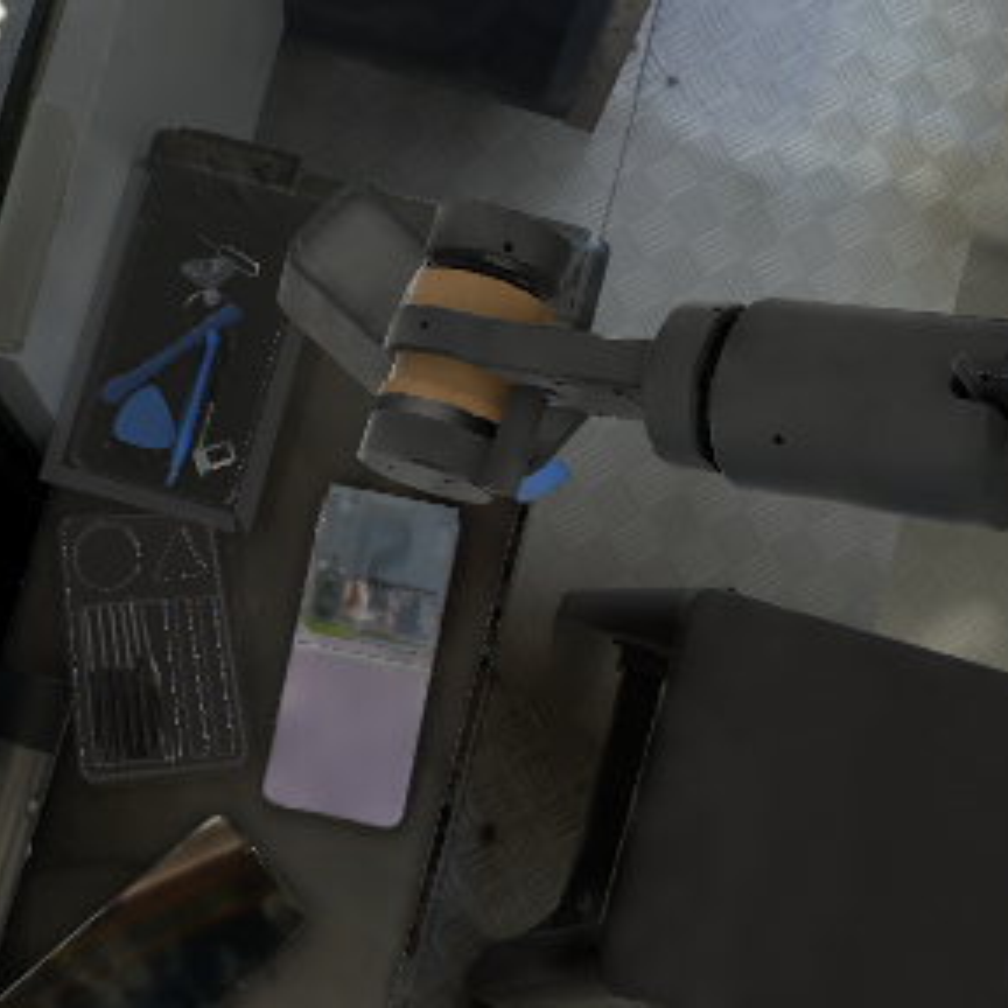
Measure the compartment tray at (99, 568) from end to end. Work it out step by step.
Physical size ≈ 13.6 cm
Opposite edges: (140, 514), (166, 776)
Apparent size = sqrt((166 - 140)^2 + (776 - 514)^2) = 263 px
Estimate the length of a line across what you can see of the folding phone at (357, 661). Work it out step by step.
Physical size ≈ 7.3 cm
Opposite edges: (291, 648), (430, 676)
Apparent size = sqrt((430 - 291)^2 + (676 - 648)^2) = 142 px
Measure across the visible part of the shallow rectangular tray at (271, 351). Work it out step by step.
Physical size ≈ 11.3 cm
Opposite edges: (87, 316), (293, 372)
Apparent size = sqrt((293 - 87)^2 + (372 - 316)^2) = 213 px
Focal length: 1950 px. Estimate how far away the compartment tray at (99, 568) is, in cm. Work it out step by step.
Depth = focal length * physical size / apparent size = 1950 * 13.6 / 263 = 100.8 cm
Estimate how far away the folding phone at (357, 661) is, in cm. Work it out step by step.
Depth = focal length * physical size / apparent size = 1950 * 7.3 / 142 = 100.2 cm
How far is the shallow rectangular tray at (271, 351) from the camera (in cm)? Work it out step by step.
Depth = focal length * physical size / apparent size = 1950 * 11.3 / 213 = 103.5 cm
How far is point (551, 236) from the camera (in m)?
0.675
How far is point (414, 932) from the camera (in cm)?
101.7
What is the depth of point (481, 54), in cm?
172.9
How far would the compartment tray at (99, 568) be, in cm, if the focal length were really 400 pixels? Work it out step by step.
Depth = focal length * physical size / apparent size = 400 * 13.6 / 263 = 20.7 cm
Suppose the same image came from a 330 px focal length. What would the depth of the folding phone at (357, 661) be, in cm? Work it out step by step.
Depth = focal length * physical size / apparent size = 330 * 7.3 / 142 = 17.0 cm
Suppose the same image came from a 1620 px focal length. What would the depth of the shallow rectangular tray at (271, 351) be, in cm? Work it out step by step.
Depth = focal length * physical size / apparent size = 1620 * 11.3 / 213 = 85.9 cm
